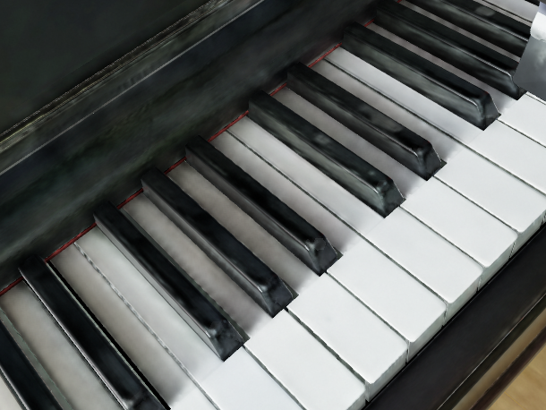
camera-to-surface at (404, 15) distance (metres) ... 0.35
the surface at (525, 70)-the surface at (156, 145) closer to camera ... surface at (525, 70)
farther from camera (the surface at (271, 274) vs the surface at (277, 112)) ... surface at (277, 112)
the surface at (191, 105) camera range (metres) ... 0.31
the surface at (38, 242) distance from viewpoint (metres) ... 0.28
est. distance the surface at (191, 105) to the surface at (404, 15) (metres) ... 0.13
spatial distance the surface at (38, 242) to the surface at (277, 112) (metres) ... 0.13
